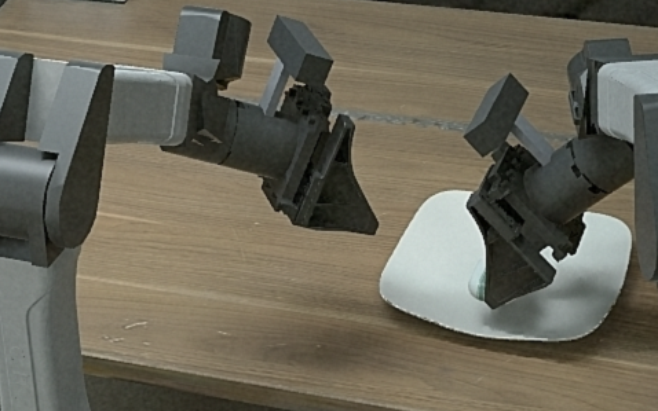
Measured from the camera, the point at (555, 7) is 2.10 meters away.
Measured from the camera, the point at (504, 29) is 2.06 meters away.
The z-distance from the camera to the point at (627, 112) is 1.31 meters.
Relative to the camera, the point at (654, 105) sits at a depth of 1.16 meters.
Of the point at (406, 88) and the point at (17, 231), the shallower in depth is the point at (17, 231).
